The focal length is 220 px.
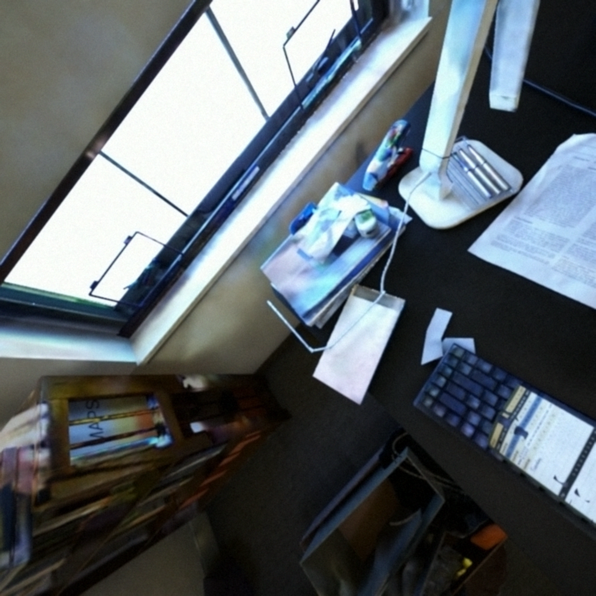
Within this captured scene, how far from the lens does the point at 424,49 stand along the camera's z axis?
0.633m

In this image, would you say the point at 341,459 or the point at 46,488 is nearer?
the point at 46,488

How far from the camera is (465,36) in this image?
0.836ft

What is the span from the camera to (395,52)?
59.4cm

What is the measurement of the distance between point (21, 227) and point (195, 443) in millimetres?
673

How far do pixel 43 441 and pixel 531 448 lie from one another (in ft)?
2.781

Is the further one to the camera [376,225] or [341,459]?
[341,459]

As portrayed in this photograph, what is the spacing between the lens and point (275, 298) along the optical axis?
0.943 m

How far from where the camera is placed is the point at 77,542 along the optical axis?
0.676 m

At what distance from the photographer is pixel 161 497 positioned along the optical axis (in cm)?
91.4

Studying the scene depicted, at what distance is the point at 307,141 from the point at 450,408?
729 mm

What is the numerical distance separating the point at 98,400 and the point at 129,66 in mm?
787

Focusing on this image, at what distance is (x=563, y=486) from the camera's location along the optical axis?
26.2 cm

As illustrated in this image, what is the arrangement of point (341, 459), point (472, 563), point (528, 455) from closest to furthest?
point (528, 455) < point (472, 563) < point (341, 459)

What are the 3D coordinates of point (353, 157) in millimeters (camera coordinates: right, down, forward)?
(182, -463, 720)

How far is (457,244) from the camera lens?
1.421 ft

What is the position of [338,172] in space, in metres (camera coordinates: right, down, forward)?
(0.134, -0.413, 0.722)
